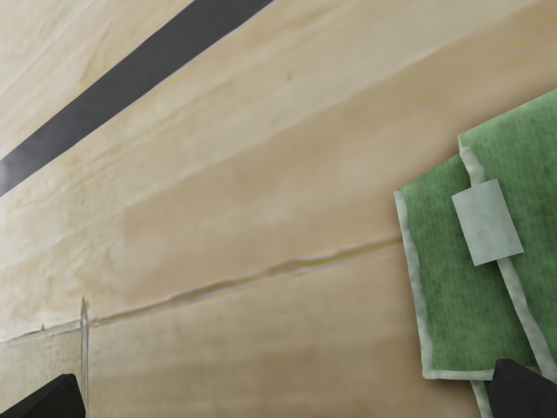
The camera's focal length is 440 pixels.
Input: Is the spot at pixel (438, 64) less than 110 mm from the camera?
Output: no
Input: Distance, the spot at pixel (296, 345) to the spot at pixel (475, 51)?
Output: 13.1 cm
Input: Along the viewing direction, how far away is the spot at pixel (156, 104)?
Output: 27.1 cm
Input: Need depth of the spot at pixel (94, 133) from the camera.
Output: 31.4 cm
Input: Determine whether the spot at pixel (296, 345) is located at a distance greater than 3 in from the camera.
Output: yes
